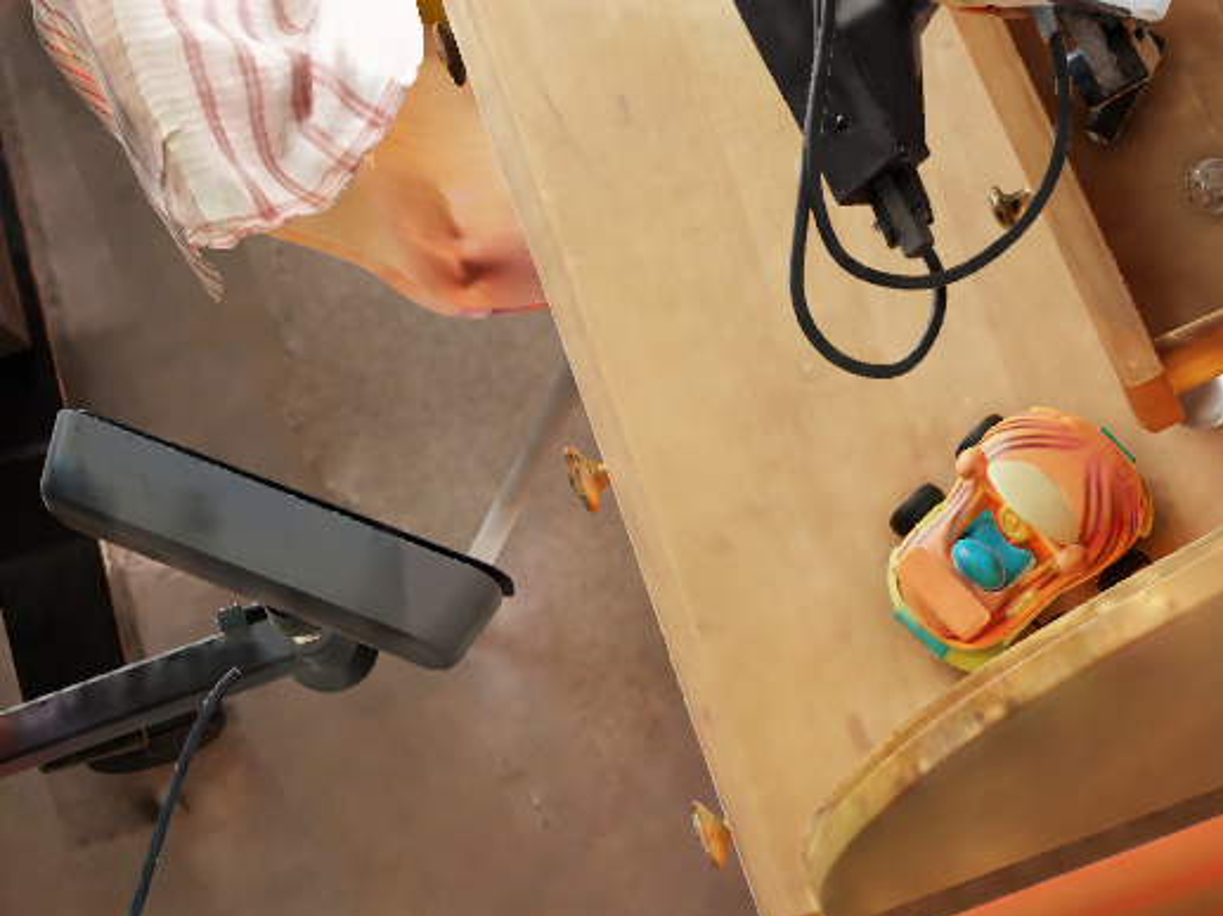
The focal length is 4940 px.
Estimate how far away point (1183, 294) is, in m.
2.048
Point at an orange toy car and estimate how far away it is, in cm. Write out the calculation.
Location: (1008, 521)
Endpoints: (892, 597), (1130, 454)
Apparent size = √((1130 - 892)² + (597 - 454)²) = 278 px
Actual size ≈ 12.2 cm
Distance from the camera = focal length · actual size / apparent size = 4940 · 12.2 / 278 = 216.8 cm
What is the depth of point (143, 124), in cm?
228.2
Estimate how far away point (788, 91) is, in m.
1.812
